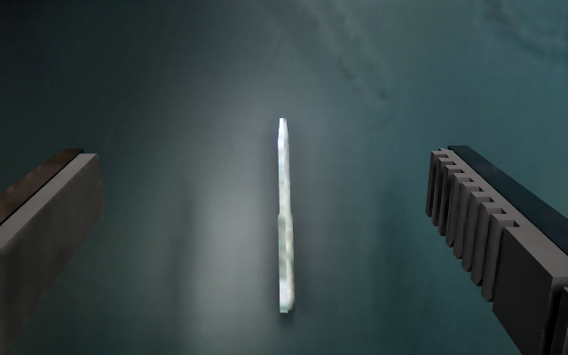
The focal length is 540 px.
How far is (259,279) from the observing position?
18.8cm

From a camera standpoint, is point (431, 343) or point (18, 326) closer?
point (18, 326)

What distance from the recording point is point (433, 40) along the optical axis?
0.660 feet

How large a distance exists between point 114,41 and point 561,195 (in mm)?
171

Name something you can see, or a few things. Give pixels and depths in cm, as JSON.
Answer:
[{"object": "thin screwdriver", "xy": [288, 253], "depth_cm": 18.4}]

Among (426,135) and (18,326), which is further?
(426,135)

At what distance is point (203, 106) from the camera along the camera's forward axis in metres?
0.196

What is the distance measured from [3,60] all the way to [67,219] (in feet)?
0.471

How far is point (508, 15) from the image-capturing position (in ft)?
0.667

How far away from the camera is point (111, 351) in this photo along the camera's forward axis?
0.601 feet

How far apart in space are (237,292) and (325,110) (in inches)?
2.82

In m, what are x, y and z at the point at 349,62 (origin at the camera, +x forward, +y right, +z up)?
(0.199, 0.024, 0.042)

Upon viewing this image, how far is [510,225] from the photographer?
69mm

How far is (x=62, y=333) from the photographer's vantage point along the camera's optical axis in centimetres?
18.4

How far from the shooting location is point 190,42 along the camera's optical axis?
0.199m

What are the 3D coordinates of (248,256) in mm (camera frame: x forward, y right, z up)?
(189, -12, -28)
